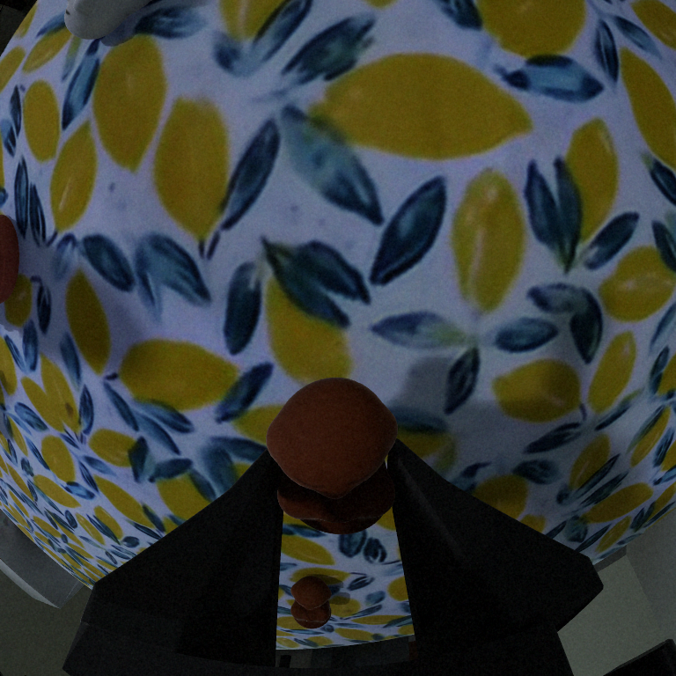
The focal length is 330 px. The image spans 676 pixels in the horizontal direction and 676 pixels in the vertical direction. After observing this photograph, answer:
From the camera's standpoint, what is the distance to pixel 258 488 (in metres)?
0.073

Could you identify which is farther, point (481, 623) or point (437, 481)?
point (437, 481)

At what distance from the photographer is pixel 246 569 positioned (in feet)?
0.253

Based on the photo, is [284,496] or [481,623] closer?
[481,623]

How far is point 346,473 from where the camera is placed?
0.071m

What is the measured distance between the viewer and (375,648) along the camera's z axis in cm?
32.9

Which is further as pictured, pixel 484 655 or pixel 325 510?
pixel 325 510

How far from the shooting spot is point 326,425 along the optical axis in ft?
0.230

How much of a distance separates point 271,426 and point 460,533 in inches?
1.95

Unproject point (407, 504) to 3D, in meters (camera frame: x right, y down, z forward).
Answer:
(0.021, 0.051, 0.092)

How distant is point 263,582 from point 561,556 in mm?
76

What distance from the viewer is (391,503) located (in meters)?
0.092

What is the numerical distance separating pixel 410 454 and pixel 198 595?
68 mm

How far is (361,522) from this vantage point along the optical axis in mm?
100

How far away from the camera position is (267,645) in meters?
0.060

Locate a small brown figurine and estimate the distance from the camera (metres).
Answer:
(327,467), 0.069 metres

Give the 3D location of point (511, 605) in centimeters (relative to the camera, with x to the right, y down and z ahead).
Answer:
(2.4, 3.6, 3.1)
